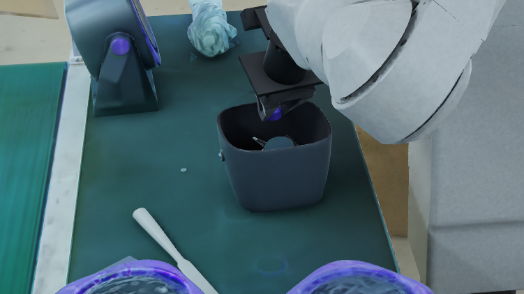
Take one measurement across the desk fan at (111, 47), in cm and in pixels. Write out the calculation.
Real size ≈ 9.8 cm
Endpoints: (81, 57), (144, 38)
Apparent size = √((144 − 81)² + (57 − 38)²) = 66 px
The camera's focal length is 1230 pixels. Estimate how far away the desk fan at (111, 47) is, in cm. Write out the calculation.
Distance = focal length × real size / apparent size = 1230 × 9.8 / 66 = 182.6 cm
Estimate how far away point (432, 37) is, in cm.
102.3
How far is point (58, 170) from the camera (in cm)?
172.6
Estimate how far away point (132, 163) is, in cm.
174.1
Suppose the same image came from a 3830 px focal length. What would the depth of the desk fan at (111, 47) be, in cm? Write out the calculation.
Distance = focal length × real size / apparent size = 3830 × 9.8 / 66 = 568.7 cm
